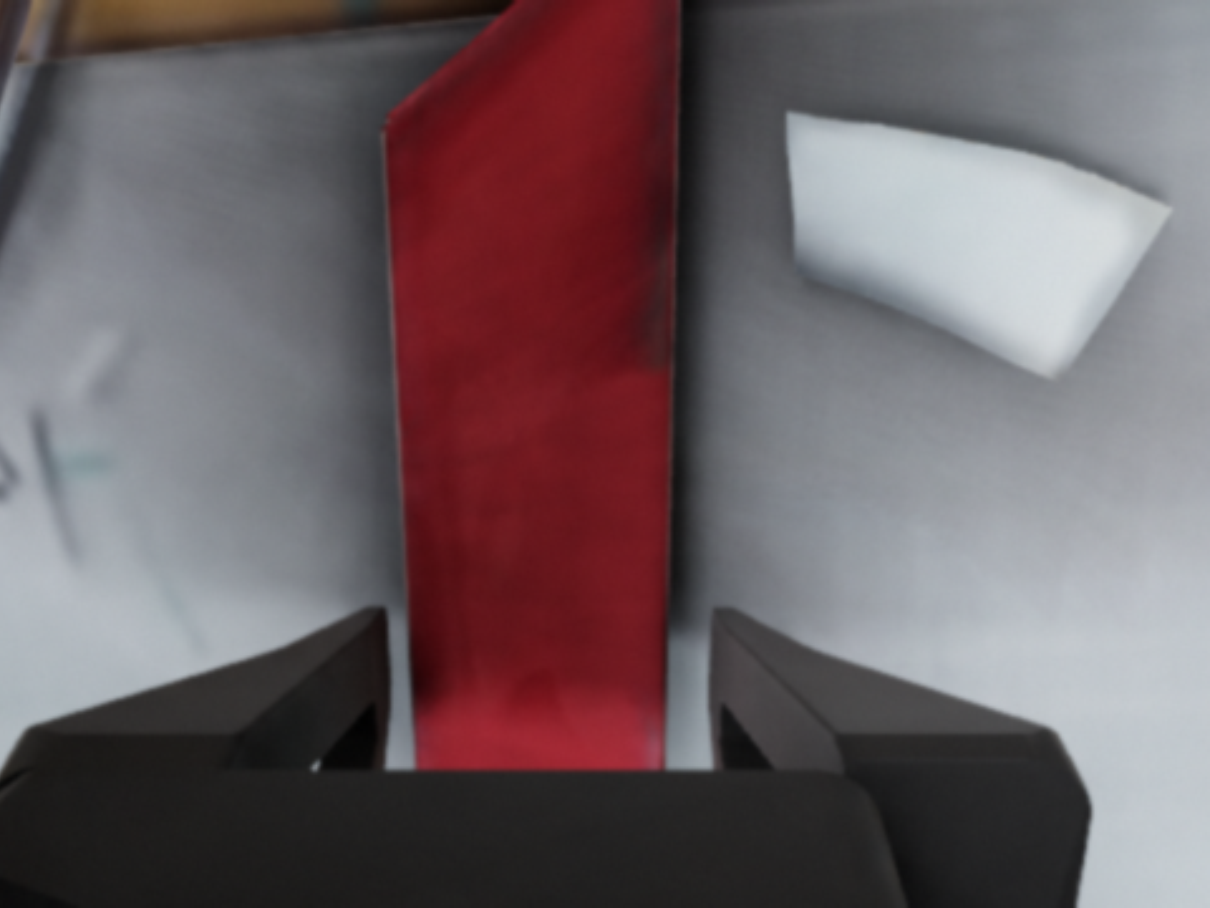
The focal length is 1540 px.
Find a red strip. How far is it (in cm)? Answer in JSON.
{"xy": [533, 558], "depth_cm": 19.1}
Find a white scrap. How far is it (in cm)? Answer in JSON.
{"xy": [1057, 261], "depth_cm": 18.2}
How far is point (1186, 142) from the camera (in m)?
0.179
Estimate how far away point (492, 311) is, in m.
0.179
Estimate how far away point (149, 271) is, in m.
0.195
